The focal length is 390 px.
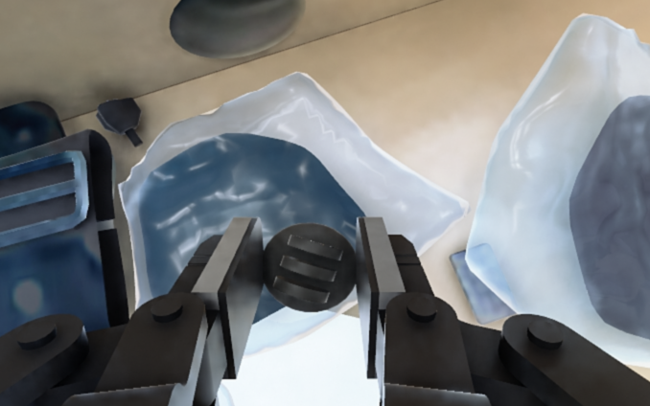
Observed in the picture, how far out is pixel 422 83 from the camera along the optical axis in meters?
0.186

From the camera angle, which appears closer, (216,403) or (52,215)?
(216,403)

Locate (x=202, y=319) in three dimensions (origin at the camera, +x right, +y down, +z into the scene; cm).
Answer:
(-2.1, 2.0, 6.6)

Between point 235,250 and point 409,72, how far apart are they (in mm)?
137

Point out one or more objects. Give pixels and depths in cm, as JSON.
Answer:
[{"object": "round black knob", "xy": [299, 258], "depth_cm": 11.1}, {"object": "small black fastener", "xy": [120, 115], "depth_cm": 17.3}]

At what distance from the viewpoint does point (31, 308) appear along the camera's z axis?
129 millimetres

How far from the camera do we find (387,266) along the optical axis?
0.082m

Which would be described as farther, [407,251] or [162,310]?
[407,251]

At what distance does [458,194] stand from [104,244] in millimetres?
150

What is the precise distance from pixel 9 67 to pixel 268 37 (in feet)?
0.320

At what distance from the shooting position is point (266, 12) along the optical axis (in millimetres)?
155

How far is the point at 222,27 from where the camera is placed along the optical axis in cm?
15.5

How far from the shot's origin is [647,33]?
183mm

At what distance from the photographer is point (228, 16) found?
150 millimetres

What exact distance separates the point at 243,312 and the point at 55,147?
10.7 centimetres

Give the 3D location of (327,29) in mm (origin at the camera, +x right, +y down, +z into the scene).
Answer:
(1, -82, 183)

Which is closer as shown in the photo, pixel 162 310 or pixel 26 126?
pixel 162 310

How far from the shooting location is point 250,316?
0.097 meters
